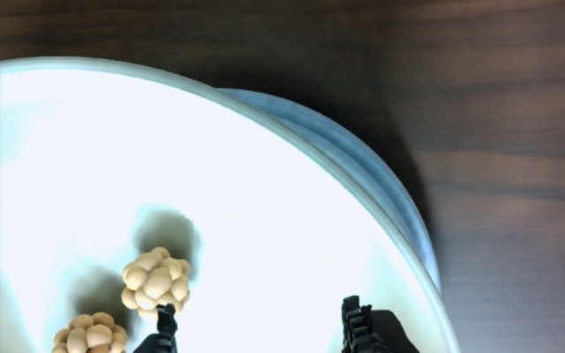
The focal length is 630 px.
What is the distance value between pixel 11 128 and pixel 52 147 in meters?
0.016

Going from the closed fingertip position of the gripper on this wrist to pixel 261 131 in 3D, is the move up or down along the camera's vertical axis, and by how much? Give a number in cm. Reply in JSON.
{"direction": "up", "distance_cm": 4.0}

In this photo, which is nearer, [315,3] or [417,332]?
[417,332]

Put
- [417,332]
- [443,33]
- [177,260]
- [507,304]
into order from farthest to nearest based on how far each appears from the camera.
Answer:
[507,304]
[443,33]
[177,260]
[417,332]

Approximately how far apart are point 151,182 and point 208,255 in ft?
0.095

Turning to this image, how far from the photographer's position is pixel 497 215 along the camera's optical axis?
224 mm

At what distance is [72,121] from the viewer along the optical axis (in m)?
0.179

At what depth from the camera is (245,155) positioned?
7.21 inches

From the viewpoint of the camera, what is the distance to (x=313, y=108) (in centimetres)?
22.3

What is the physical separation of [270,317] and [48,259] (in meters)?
0.074

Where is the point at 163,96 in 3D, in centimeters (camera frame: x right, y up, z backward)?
(-3.2, 2.1, -16.7)

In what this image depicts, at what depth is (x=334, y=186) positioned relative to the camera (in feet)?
0.559

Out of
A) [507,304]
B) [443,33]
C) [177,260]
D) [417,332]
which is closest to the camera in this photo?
[417,332]

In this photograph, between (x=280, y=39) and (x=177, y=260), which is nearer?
(x=177, y=260)

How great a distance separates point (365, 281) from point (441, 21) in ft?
0.300

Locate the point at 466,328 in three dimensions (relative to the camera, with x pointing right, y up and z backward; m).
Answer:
(0.069, -0.057, -0.236)

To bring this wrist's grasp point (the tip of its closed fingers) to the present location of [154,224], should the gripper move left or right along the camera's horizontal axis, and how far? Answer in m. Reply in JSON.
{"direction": "left", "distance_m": 0.038}

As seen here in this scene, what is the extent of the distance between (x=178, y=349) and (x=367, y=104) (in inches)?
4.13

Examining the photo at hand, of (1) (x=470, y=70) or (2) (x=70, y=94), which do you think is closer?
(2) (x=70, y=94)

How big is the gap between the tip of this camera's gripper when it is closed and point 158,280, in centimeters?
8.9

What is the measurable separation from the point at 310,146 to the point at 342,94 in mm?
105

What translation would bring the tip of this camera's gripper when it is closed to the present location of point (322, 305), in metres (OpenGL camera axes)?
(0.014, -0.013, -0.099)

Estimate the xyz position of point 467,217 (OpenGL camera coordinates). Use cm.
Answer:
(6.6, -1.5, -22.5)

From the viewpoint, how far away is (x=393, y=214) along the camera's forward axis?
0.191 metres

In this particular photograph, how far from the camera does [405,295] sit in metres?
0.164

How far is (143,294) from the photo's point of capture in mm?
178

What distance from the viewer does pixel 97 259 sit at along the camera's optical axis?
20.1cm
